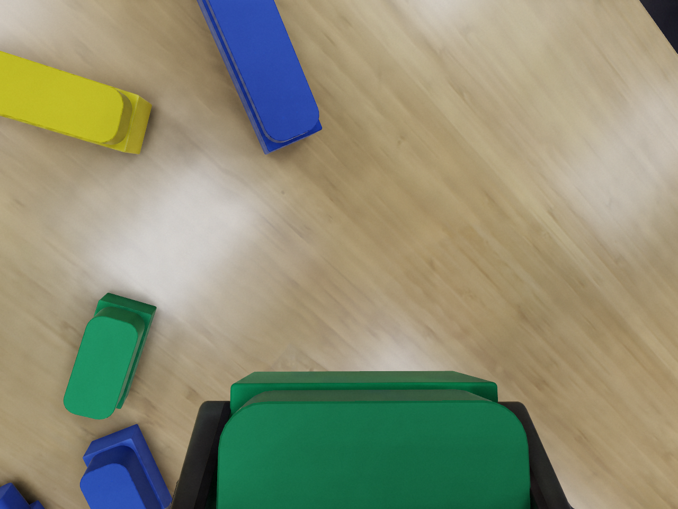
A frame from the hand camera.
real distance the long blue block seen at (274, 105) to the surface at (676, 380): 382 mm
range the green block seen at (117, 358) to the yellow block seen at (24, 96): 143 mm
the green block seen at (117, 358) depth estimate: 287 mm
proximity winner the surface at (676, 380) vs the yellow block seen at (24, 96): The yellow block seen at (24, 96)
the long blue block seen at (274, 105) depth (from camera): 243 mm
